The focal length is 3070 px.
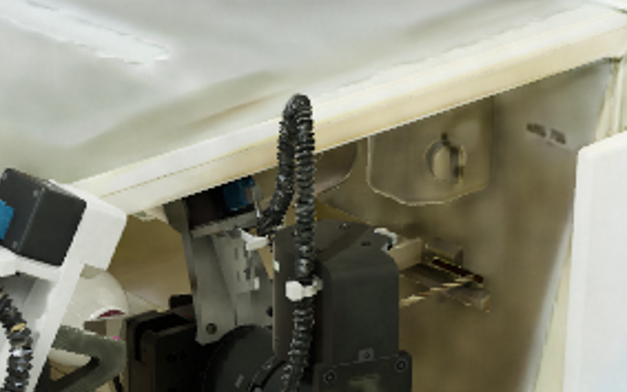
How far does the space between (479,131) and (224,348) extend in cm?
29.6

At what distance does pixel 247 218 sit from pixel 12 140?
5.34 inches

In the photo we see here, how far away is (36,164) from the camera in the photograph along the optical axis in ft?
4.88

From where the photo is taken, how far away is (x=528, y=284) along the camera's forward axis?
1832 millimetres

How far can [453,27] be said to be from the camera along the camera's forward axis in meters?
1.69

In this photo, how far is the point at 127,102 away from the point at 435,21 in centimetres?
21.4

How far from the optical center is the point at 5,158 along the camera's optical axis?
1494 millimetres

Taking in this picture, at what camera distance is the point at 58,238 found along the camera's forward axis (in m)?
1.21

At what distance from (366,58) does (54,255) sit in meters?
0.46

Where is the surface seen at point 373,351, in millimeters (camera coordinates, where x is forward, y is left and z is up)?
(1494, -29, -75)

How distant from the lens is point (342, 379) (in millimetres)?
1492

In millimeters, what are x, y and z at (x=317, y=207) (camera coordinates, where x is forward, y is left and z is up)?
(1928, -3, -7)

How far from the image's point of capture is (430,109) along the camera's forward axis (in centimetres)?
163.7

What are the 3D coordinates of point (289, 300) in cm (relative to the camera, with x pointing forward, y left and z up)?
(150.4, 1.2, -5.1)

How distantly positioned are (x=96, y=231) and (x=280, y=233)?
1.021 feet

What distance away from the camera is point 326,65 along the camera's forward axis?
1.63m

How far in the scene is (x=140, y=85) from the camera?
159.4cm
